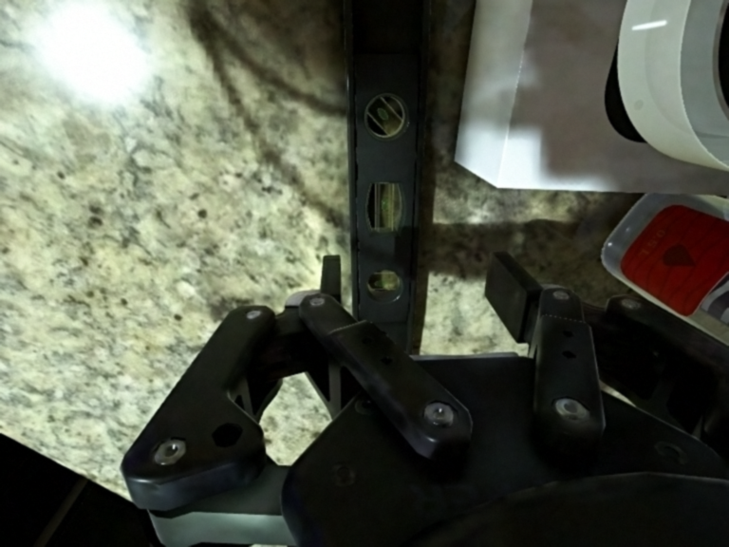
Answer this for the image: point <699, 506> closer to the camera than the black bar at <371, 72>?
Yes.
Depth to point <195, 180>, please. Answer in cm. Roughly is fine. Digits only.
22
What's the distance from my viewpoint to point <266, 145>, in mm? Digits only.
210
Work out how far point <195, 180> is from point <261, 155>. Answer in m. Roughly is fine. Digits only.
0.04
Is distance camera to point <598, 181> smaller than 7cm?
No.
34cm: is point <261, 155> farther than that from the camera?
No.
